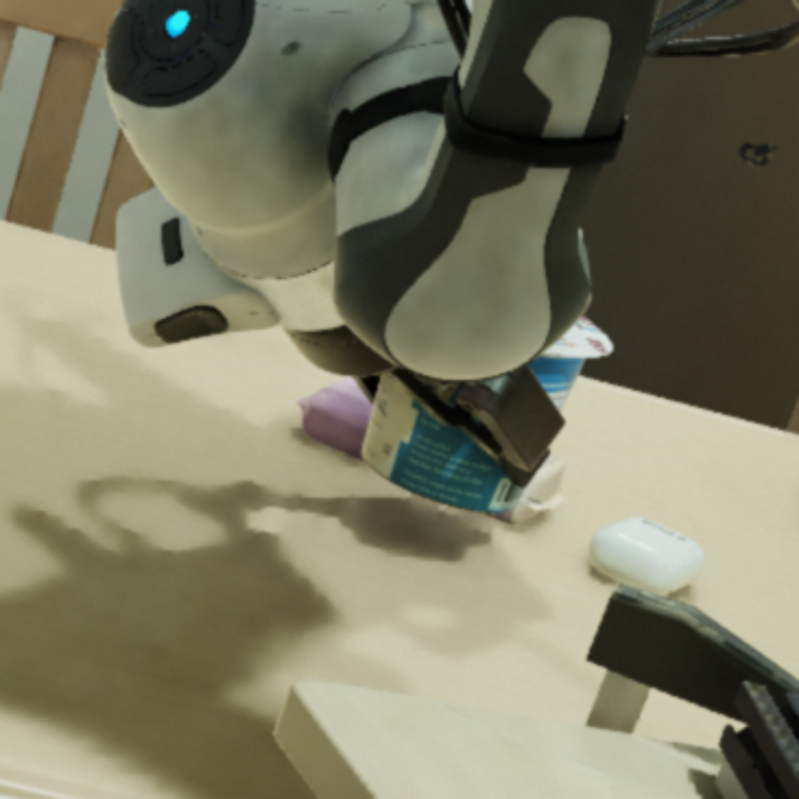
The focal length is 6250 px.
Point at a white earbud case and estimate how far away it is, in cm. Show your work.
Position in the image: (647, 549)
Edge pixels: (596, 532), (696, 578)
Size in the image = √((696 - 596)² + (578 - 532)²) = 110 px
Physical size ≈ 5.1 cm
Depth = focal length · physical size / size in the image = 6250 · 5.1 / 110 = 289.8 cm
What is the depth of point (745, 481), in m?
3.00
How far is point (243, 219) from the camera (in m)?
2.51
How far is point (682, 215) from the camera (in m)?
4.69
